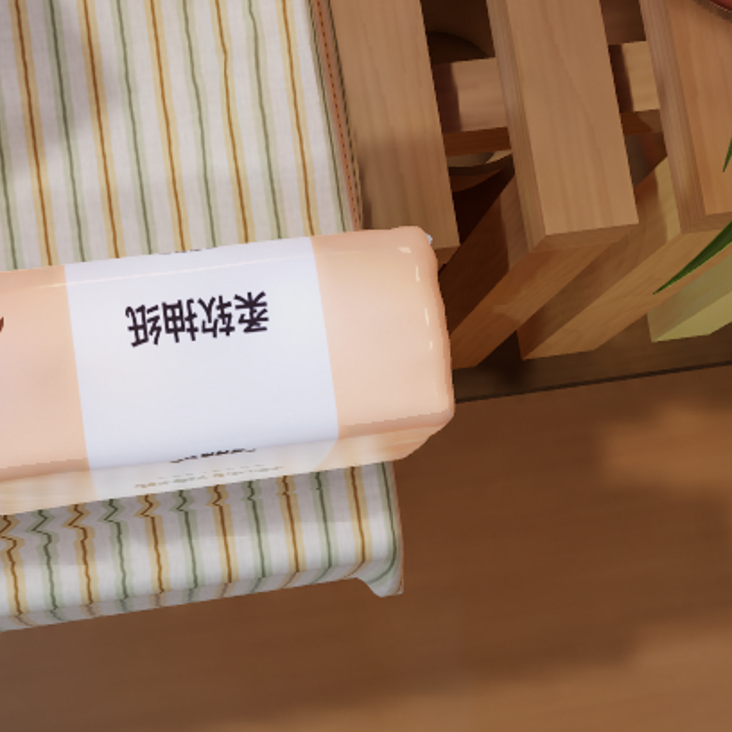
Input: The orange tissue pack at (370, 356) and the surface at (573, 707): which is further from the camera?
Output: surface at (573, 707)
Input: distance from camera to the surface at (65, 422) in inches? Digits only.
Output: 16
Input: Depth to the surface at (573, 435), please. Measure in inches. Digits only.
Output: 32
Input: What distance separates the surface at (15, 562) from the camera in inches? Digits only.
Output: 19
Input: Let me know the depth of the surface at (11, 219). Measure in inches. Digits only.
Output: 19
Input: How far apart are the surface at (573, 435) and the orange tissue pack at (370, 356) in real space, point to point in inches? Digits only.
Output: 16
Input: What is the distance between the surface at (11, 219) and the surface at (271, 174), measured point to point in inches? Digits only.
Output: 3
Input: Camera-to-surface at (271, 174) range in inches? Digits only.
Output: 20
